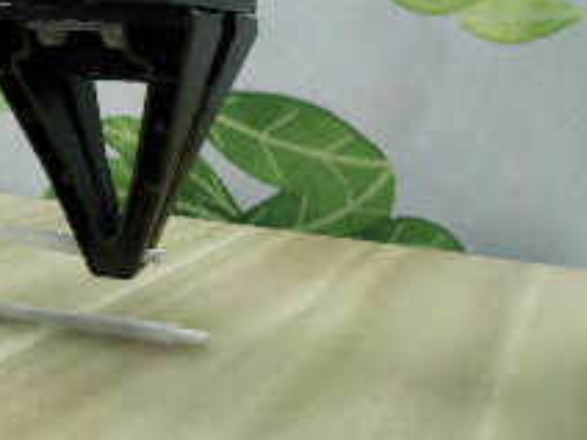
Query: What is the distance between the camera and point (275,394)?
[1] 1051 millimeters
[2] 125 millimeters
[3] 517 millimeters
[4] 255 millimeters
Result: 4
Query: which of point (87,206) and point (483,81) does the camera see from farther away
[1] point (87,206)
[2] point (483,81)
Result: 2
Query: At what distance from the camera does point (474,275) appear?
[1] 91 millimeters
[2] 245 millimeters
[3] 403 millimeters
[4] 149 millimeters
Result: 3
